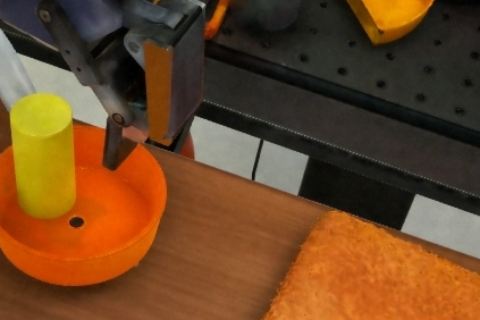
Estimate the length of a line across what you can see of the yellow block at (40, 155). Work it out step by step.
Real span ~ 2.9 cm
Opposite edges: (13, 157), (73, 154)
Span in the image = sqrt((73 - 13)**2 + (157 - 154)**2) = 60 px
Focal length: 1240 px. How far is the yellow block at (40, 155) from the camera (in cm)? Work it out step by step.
Depth = focal length * real span / span in the image = 1240 * 2.9 / 60 = 59.9 cm
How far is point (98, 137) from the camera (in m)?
0.637
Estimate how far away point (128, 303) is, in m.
0.609
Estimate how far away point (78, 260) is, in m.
0.578
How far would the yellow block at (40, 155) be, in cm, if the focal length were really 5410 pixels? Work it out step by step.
Depth = focal length * real span / span in the image = 5410 * 2.9 / 60 = 261.5 cm
